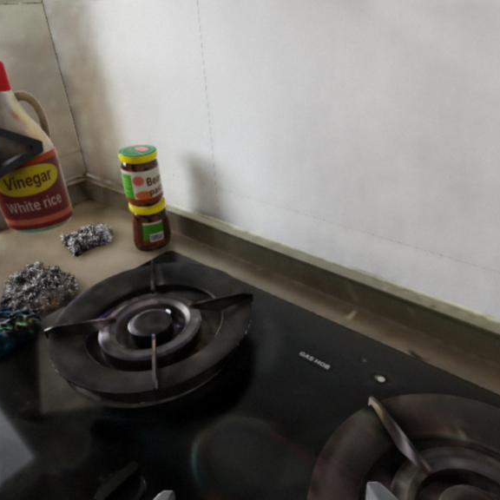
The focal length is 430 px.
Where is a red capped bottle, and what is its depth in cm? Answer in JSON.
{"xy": [49, 203], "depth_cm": 59.6}
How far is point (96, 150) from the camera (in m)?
0.945
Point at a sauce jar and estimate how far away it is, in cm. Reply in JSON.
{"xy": [133, 173], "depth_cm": 71.3}
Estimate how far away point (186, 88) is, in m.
0.688
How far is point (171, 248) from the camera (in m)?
0.797
